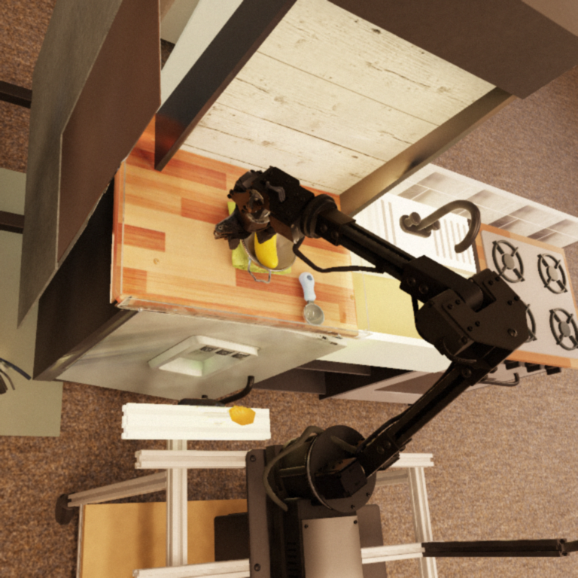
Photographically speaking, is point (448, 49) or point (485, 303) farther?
point (448, 49)

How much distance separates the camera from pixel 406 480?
1.019 meters

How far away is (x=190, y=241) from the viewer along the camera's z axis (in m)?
0.866

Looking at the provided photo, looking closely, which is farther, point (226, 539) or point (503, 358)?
point (226, 539)

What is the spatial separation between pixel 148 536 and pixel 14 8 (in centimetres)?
117.1

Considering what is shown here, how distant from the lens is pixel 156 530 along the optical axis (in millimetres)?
1070

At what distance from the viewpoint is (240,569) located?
771 mm

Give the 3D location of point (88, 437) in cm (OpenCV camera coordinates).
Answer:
(-38.4, 28.5, 122.2)

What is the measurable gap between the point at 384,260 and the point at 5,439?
2.796 ft

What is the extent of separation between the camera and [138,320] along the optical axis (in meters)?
0.902

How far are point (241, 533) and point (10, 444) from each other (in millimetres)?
449

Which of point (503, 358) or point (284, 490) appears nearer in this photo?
point (503, 358)

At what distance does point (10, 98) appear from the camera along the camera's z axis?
1339mm

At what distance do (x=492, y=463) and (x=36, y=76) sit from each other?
1.561 metres

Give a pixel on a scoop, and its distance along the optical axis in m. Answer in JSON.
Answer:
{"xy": [312, 313], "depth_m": 0.943}

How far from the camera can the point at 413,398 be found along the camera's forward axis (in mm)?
1630

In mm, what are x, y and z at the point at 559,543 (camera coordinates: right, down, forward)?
(325, 305, 767)

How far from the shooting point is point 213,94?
746 mm
